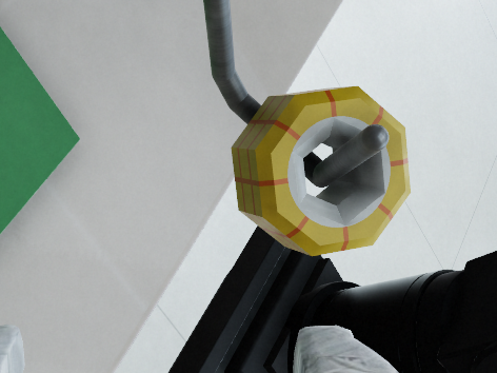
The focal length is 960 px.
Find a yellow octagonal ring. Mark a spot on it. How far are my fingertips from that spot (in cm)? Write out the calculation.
Where the fingertips would meet: at (154, 348), depth ≈ 13.7 cm
Yellow octagonal ring: at (373, 200), depth ≈ 16.7 cm
Ahead = object depth - fingertip depth = 16.7 - 13.7 = 3.0 cm
Right of the fingertips ≈ 3.8 cm
Down from the fingertips ≈ -2.3 cm
Total distance = √(ahead² + right² + down²) = √(3.0² + 3.8² + (-2.3)²) = 5.4 cm
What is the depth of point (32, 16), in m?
0.325
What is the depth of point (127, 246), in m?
0.348
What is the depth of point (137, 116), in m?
0.357
